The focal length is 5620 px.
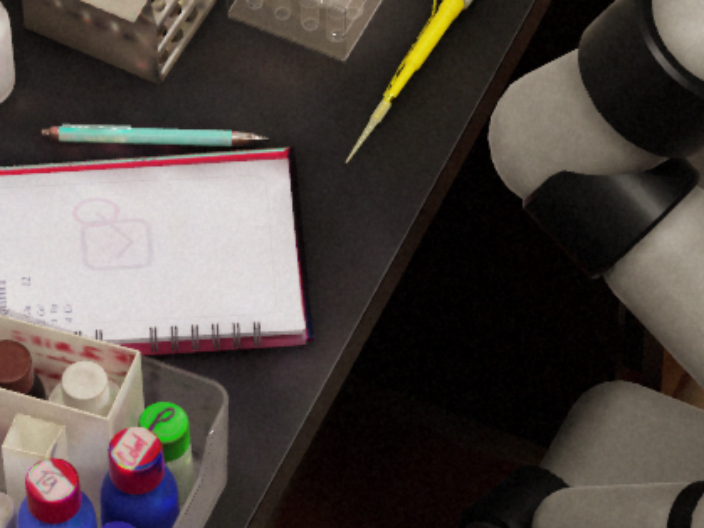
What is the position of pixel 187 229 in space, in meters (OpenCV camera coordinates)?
(-0.099, -0.021, 3.382)

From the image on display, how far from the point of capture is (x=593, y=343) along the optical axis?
13.927ft

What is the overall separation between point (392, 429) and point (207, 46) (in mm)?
965

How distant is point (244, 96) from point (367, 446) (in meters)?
0.969

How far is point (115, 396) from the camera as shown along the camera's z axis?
10.618ft

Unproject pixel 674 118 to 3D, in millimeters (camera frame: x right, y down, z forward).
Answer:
(180, -81, 3144)

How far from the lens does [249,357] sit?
335.2cm

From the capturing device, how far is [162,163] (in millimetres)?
3428

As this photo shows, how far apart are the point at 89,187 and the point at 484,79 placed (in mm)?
257

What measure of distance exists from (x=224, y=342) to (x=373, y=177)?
15.6cm

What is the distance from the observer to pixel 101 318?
10.958 feet

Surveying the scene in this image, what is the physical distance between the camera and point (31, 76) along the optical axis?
11.389 feet

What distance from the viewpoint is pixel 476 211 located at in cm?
417.2

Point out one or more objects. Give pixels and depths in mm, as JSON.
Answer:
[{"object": "open spiral notebook", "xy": [103, 259], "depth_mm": 3368}, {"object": "clear plastic tube rack", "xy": [316, 14], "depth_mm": 3444}]

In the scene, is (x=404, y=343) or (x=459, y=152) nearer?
(x=459, y=152)

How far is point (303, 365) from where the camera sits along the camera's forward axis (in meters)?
3.348

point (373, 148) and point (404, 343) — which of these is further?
point (404, 343)
